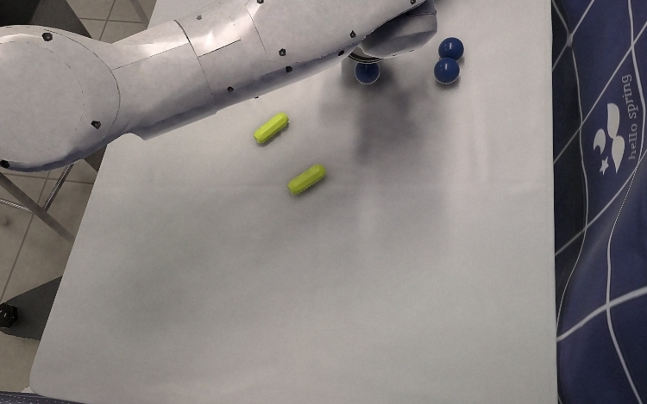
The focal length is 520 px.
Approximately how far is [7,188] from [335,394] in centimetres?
97.9

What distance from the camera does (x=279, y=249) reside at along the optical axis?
0.65 m

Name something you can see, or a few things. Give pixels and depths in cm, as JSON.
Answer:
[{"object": "dark blue ball", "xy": [449, 46], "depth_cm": 70.9}, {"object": "yellow-green stick", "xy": [314, 176], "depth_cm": 66.6}, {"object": "stool", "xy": [68, 237], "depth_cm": 138.8}]

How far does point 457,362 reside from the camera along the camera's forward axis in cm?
58.4

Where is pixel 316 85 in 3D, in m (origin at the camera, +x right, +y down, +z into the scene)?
(-0.010, -0.164, 0.738)

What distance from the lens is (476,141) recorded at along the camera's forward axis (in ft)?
2.26

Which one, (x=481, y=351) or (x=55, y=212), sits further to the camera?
(x=55, y=212)

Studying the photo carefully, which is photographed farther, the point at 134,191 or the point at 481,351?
the point at 134,191

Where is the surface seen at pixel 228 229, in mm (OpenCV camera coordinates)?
(-121, 35, 663)

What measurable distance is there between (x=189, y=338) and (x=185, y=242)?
11.9 centimetres

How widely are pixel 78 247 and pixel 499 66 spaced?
2.011 ft

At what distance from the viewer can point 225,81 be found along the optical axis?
1.350ft

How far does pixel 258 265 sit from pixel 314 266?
6.9cm

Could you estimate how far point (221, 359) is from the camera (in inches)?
23.70

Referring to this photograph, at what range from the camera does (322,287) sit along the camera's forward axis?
2.056 ft

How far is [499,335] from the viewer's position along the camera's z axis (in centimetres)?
59.2

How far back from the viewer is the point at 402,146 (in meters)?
0.69

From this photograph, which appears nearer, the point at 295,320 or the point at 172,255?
the point at 295,320
